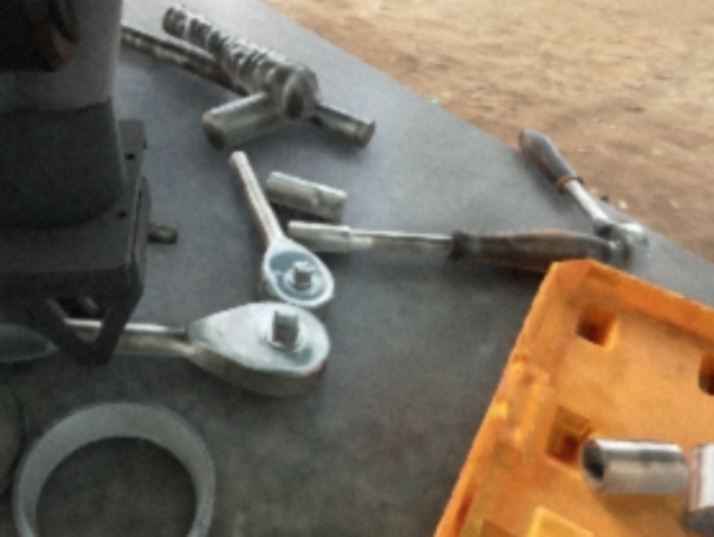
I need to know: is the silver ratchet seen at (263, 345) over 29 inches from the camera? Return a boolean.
false
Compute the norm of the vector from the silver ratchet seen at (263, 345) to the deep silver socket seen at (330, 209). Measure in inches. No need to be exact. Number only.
5
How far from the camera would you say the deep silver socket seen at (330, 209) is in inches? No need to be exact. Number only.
17
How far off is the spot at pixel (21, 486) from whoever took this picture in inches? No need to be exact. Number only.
10
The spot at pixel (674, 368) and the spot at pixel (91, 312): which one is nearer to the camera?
spot at pixel (91, 312)
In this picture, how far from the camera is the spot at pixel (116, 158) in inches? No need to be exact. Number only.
10
